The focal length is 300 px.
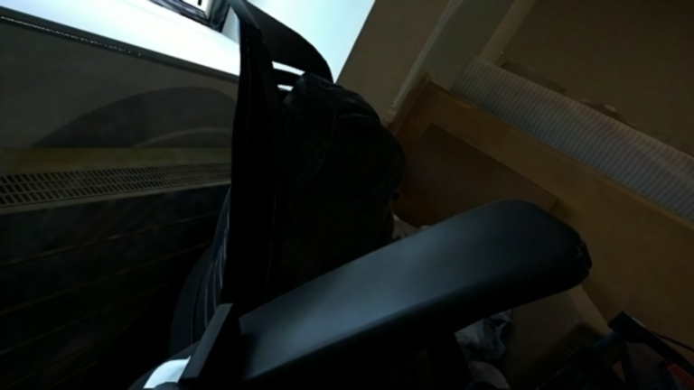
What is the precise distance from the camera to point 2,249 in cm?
30.5

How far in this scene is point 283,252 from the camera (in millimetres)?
403

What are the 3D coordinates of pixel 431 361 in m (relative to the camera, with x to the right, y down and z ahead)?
(0.036, 0.071, 0.126)

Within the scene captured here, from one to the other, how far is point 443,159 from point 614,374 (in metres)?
0.859

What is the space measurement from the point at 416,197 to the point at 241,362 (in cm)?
114.8

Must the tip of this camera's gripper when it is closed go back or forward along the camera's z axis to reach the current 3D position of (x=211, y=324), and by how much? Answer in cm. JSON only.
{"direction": "back", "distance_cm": 2.9}

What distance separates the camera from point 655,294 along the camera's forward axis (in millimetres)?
1117

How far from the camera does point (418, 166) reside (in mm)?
1223

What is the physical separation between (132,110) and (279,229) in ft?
1.436

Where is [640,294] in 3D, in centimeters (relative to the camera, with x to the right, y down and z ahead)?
(112.9, 38.5, 113.8)

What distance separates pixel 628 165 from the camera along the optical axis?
1115 mm

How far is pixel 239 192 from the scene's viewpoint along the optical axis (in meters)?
0.157

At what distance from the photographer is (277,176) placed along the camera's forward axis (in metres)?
0.148

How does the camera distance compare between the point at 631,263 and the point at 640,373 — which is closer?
the point at 640,373

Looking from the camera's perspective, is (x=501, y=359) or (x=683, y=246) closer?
(x=501, y=359)

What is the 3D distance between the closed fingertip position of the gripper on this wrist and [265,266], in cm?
4.5

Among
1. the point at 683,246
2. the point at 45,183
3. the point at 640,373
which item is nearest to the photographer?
the point at 45,183

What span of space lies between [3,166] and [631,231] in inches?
66.24

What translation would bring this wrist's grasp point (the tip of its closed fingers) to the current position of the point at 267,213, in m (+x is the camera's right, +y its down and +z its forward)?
(-0.036, -0.043, 0.009)

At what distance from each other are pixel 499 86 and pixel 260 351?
145.5cm

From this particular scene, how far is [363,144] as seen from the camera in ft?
1.499

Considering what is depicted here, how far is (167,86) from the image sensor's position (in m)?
0.471

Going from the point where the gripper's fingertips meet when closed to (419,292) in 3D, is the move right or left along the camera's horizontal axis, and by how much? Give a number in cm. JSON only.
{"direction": "right", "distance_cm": 3.3}

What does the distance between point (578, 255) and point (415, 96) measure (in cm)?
141.0

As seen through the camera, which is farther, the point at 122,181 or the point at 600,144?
the point at 600,144

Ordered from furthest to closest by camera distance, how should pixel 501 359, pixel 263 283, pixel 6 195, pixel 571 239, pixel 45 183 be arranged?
pixel 501 359 → pixel 45 183 → pixel 6 195 → pixel 263 283 → pixel 571 239

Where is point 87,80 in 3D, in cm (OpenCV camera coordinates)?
(-33.6, -14.8, 38.3)
